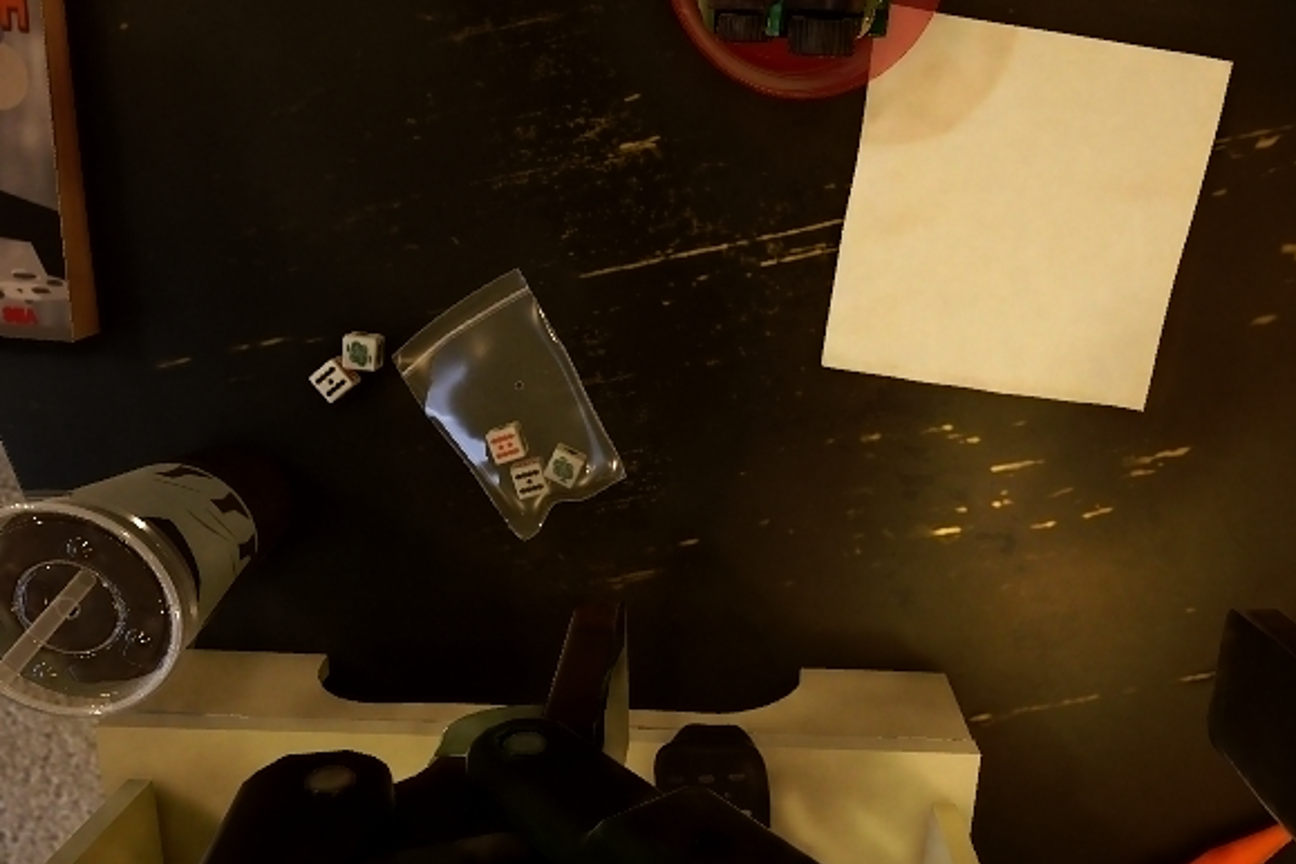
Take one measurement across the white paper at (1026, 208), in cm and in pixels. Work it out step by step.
True size ≈ 16.6 cm
Opposite edges: (997, 391), (1056, 31)
Size in the image = √((1056 − 997)² + (391 − 31)²) = 365 px
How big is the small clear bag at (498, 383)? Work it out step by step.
True size ≈ 11.2 cm
Opposite edges: (450, 307), (574, 501)
Size in the image = √((574 − 450)² + (501 − 307)²) = 230 px
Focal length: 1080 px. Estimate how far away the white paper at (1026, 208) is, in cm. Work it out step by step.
Depth = focal length × true size / size in the image = 1080 × 16.6 / 365 = 49.1 cm
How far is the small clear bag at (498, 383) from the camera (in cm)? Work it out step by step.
Depth = focal length × true size / size in the image = 1080 × 11.2 / 230 = 52.6 cm
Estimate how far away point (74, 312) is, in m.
0.51
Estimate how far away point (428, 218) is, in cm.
51.9
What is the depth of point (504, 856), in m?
0.11
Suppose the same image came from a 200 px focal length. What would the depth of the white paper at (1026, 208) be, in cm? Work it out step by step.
Depth = focal length × true size / size in the image = 200 × 16.6 / 365 = 9.1 cm
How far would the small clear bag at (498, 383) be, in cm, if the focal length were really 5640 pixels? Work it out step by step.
Depth = focal length × true size / size in the image = 5640 × 11.2 / 230 = 274.6 cm
